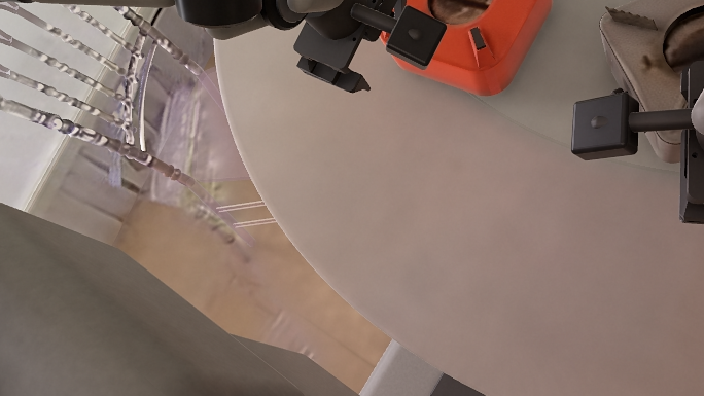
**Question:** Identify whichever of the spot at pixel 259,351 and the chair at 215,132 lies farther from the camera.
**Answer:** chair at 215,132

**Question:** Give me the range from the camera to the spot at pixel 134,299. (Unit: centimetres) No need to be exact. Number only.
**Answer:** 27

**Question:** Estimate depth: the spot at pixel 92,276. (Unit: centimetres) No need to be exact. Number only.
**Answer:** 27

